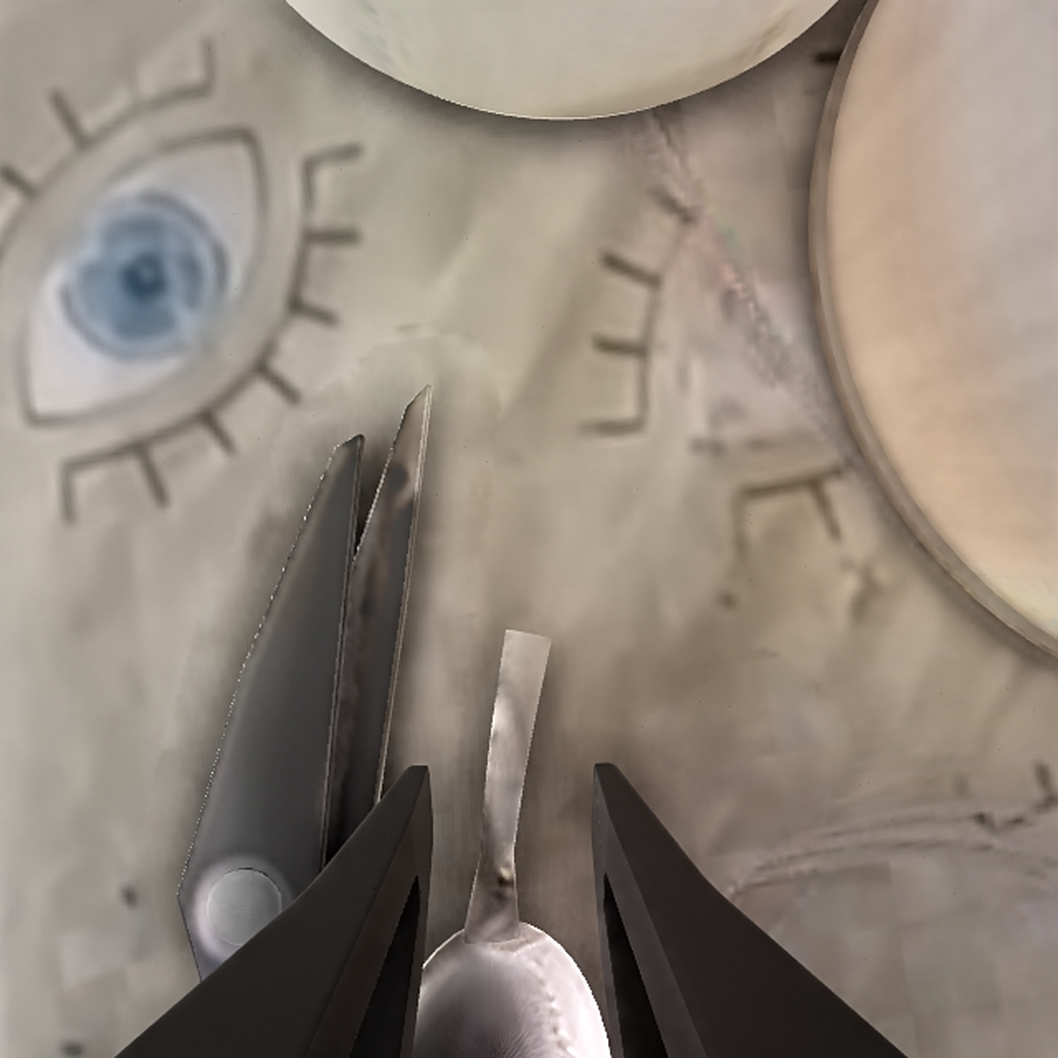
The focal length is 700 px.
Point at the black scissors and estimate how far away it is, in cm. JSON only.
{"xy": [323, 670], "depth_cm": 11.3}
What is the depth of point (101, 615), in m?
0.121
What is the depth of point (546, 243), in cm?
12.3
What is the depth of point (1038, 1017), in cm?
12.1
